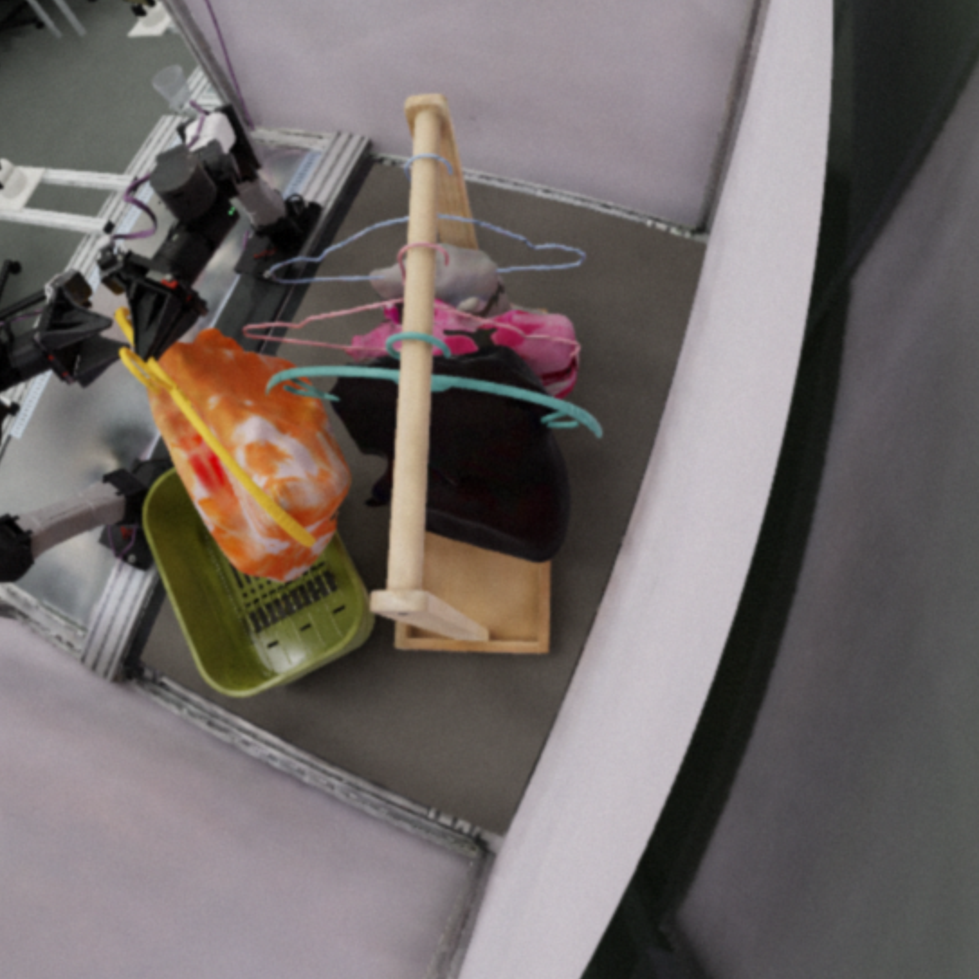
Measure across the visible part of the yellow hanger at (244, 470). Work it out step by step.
Physical span: about 27.4 cm
Edge pixels: (125, 347), (313, 542)
Span in the image = sqrt((313 - 125)^2 + (542 - 347)^2) = 271 px
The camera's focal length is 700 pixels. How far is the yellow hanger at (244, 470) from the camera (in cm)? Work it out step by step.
Distance from the camera = focal length * physical span / span in the image = 700 * 27.4 / 271 = 70.8 cm
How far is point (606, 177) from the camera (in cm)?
123.7
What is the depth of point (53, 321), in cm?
72.9
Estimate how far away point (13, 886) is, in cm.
44.5
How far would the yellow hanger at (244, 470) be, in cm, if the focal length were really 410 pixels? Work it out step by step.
Distance from the camera = focal length * physical span / span in the image = 410 * 27.4 / 271 = 41.5 cm
